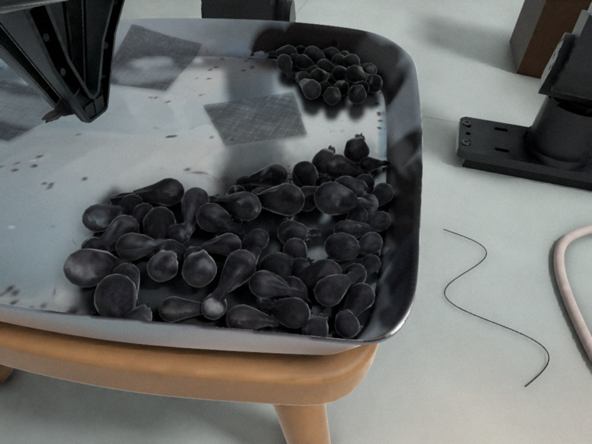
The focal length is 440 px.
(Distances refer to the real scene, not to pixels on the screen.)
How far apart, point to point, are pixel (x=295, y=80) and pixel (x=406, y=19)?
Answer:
About 59.1 cm
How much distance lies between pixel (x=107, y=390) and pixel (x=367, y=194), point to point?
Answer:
About 23.3 cm
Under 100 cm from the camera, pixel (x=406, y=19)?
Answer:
Yes
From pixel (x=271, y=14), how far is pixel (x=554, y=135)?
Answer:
About 29.7 cm
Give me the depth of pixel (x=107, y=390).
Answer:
About 30.1 cm
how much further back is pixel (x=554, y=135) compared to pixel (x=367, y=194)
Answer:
About 24.0 cm
